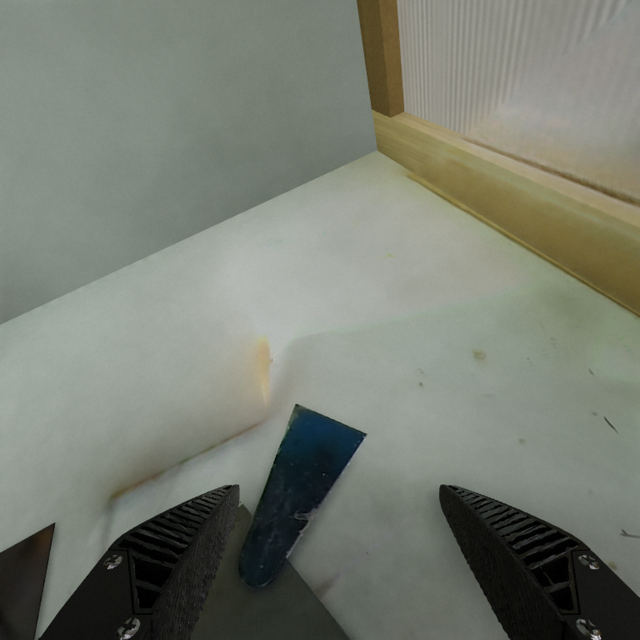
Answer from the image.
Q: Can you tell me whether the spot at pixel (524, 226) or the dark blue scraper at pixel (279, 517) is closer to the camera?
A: The dark blue scraper at pixel (279, 517) is in front.
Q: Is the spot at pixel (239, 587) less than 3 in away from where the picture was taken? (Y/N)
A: N
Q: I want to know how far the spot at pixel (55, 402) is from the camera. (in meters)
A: About 0.305 m.
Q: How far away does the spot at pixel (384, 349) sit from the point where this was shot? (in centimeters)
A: The camera is 24.0 cm from the spot at pixel (384, 349).
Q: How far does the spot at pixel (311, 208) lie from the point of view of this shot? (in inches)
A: Approximately 15.9 in.
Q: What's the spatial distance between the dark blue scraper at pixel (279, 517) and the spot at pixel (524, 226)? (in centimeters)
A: I'd say 28.5 cm.
